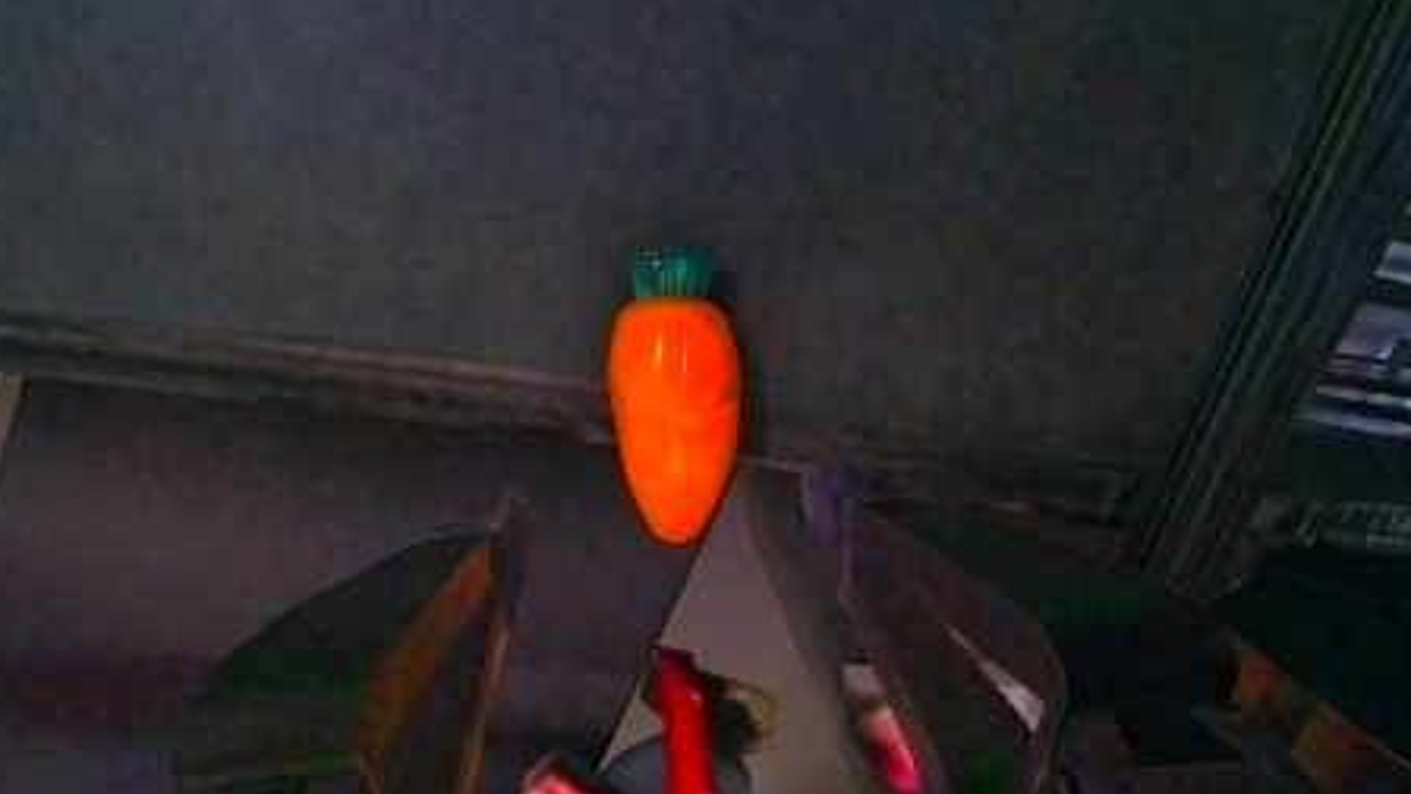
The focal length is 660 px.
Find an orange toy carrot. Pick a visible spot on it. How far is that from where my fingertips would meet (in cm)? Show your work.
Where the fingertips would meet: pixel (663, 485), depth ~ 15.0 cm
Orange toy carrot: pixel (685, 474), depth ~ 18.1 cm
Forward = object depth - fingertip depth = 18.1 - 15.0 = 3.1 cm
Right of the fingertips ~ 0.7 cm
Down from the fingertips ~ 0.1 cm
Total distance = sqrt(forward**2 + right**2 + down**2) = sqrt(3.1**2 + 0.7**2 + 0.1**2) = 3.2 cm
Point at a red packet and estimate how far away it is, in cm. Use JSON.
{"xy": [691, 792], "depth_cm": 46.9}
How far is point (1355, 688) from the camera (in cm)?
34.8
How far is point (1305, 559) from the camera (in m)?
0.243
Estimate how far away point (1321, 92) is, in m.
0.192
